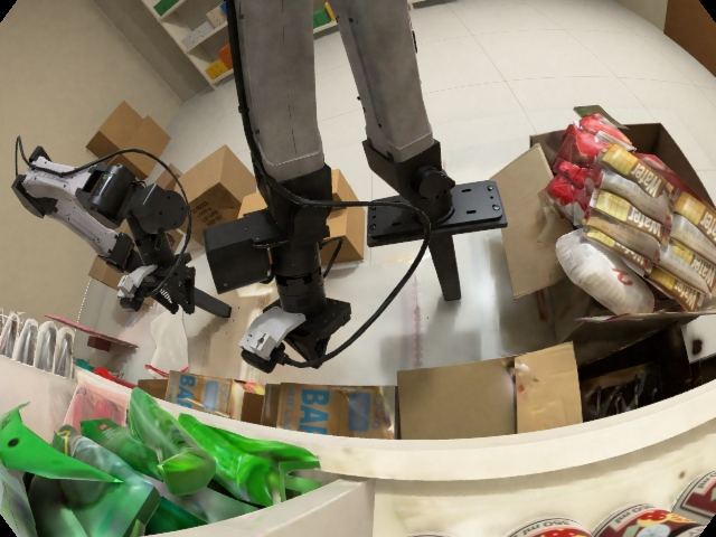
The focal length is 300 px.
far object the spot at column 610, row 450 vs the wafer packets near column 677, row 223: the wafer packets near column 677, row 223
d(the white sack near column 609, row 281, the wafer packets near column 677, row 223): 13 centimeters
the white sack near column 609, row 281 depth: 31 centimeters
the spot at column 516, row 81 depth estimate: 98 centimeters
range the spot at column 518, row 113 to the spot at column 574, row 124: 56 centimeters
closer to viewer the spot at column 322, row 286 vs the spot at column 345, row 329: the spot at column 322, row 286
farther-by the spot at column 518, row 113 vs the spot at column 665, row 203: 66 centimeters
